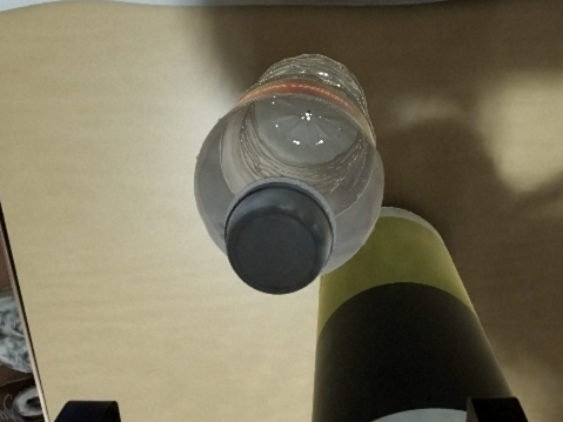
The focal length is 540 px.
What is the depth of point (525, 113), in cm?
33.0
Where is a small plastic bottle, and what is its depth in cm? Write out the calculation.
Pixel: (335, 142)
Opposite edges: (203, 142), (384, 176)
Size in the image = √((384 - 203)² + (176 - 142)²) = 184 px
Real size ≈ 5.9 cm
Depth = focal length · real size / size in the image = 540 · 5.9 / 184 = 17.3 cm
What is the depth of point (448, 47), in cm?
31.8
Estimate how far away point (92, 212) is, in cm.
35.0
